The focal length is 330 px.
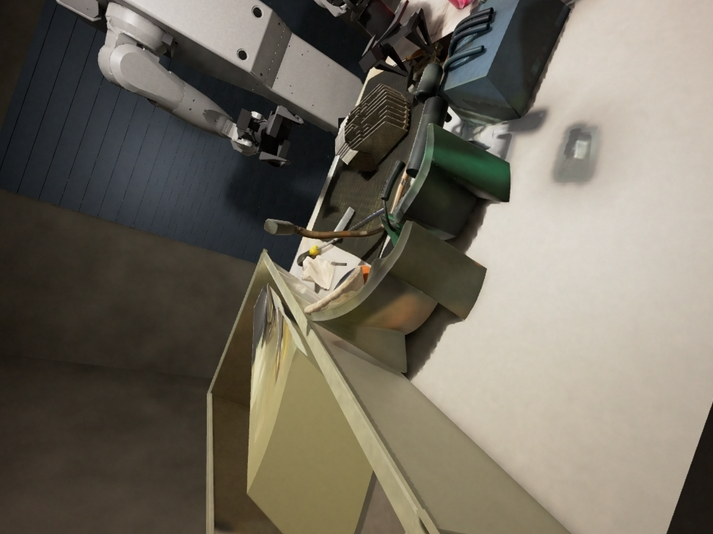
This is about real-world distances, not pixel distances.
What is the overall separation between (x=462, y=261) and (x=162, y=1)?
0.989 meters

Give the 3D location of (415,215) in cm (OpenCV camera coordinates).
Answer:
(8.5, -7.4, 47.3)

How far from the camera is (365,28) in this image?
0.659 meters

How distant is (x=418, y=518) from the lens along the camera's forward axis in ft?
0.784

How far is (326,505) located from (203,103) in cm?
118.3

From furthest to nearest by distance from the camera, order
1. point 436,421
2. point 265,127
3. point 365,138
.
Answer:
point 265,127
point 365,138
point 436,421

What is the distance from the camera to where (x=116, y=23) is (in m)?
0.854

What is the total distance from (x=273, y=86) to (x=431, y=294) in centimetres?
91.6

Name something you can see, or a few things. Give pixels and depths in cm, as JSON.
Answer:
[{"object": "crumpled white tissue", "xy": [320, 275], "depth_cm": 86.6}, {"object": "blue-grey box", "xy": [505, 69], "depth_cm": 45.6}]

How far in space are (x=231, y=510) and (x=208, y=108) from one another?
3.790ft

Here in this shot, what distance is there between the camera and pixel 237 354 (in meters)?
0.940

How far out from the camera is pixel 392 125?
2.331ft

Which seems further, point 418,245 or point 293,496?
point 293,496

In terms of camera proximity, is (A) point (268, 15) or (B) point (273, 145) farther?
(A) point (268, 15)

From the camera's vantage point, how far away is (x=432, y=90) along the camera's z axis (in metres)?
0.516

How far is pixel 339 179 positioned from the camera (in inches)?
38.98

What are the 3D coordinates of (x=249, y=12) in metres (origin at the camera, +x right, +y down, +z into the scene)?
(-0.297, -0.707, 0.897)

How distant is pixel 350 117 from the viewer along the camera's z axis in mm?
839
